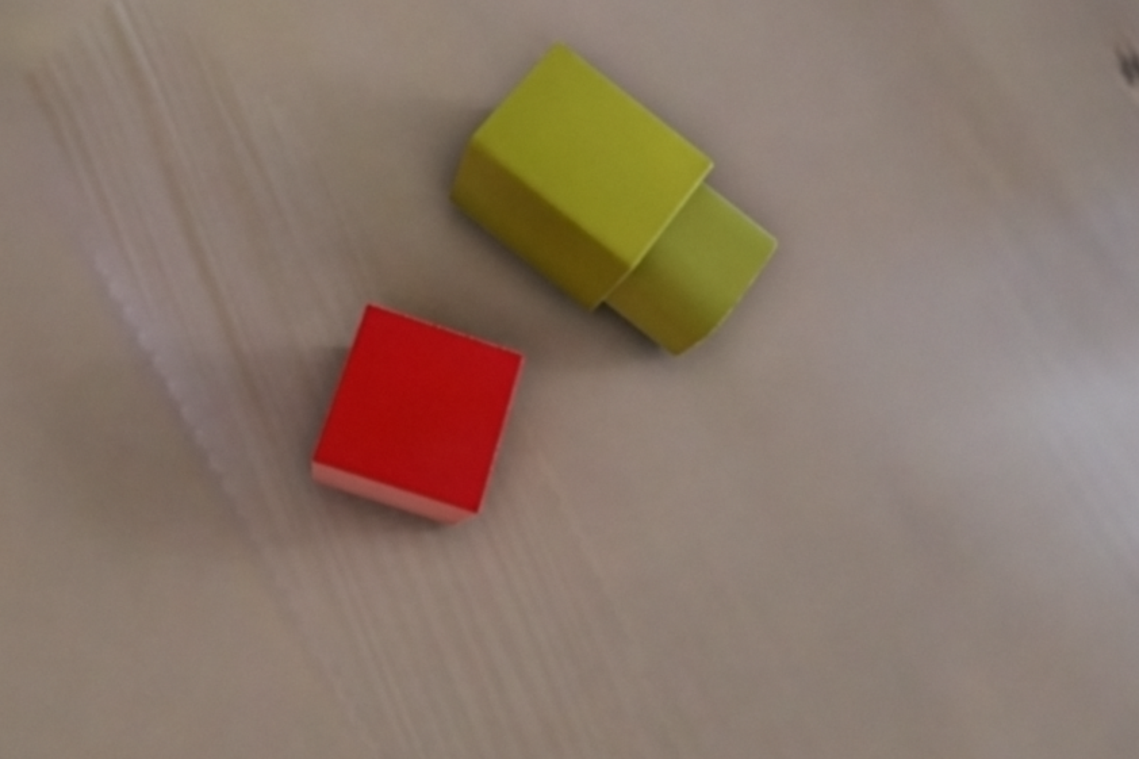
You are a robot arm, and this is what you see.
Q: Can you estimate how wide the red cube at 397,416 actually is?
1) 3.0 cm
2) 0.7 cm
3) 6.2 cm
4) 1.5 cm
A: 1
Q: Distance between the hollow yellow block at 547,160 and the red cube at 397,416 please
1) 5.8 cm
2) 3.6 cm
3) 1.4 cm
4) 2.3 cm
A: 1
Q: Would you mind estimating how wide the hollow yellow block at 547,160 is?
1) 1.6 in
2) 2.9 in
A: 1
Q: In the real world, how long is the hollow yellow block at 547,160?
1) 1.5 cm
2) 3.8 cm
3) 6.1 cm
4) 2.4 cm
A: 3
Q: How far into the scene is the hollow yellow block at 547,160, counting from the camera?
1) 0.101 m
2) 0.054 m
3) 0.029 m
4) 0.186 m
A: 4
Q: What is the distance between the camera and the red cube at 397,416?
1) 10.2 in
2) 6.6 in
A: 2
